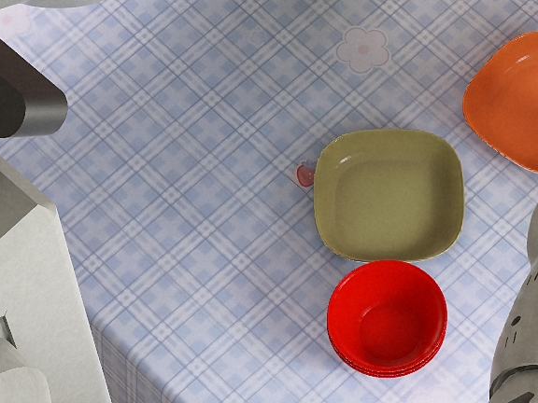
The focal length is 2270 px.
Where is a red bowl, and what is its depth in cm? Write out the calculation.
Pixel: (393, 327)
Edges: (326, 315), (447, 315)
Size in pixels = 447 - 326 = 121 px
Real size ≈ 11.1 cm
Depth = focal length × real size / size in pixels = 2270 × 11.1 / 121 = 208.2 cm
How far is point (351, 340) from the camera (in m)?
2.12
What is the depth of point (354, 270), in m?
2.12
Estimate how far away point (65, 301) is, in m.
1.47
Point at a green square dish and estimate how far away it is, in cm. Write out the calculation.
Pixel: (364, 217)
Edges: (313, 195), (464, 195)
Size in pixels = 464 - 313 = 151 px
Real size ≈ 14.6 cm
Depth = focal length × real size / size in pixels = 2270 × 14.6 / 151 = 219.5 cm
